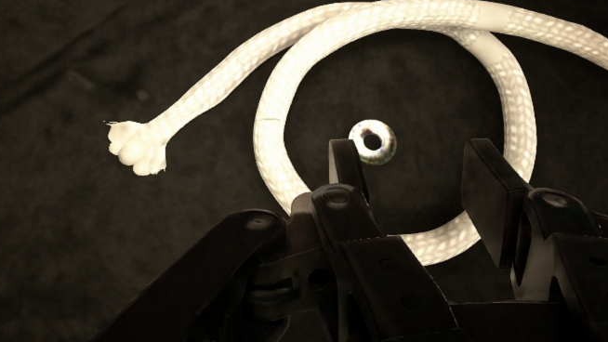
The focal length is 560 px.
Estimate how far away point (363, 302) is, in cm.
8.4
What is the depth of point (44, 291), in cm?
21.7
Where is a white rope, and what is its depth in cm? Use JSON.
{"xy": [315, 23], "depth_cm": 26.1}
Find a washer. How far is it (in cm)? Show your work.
Position in the image: (363, 130)
Endpoints: (363, 120), (385, 162)
Size in pixels = sqrt((385 - 363)^2 + (162 - 120)^2) = 47 px
True size: about 2.2 cm
Distance = focal length * true size / size in pixels = 560 * 2.2 / 47 = 26.2 cm
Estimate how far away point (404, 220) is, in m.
0.246
